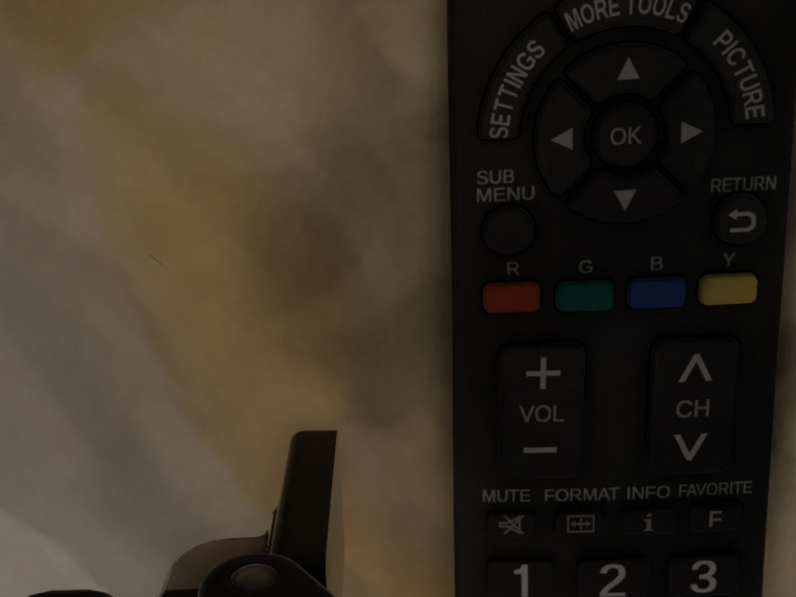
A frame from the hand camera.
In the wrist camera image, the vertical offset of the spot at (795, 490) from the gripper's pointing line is 12 millimeters down.
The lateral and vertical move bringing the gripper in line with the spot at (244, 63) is 54 millimeters left and 59 millimeters up.
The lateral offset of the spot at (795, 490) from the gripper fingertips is 39 millimeters right.
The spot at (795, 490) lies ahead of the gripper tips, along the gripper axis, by 11 millimeters.
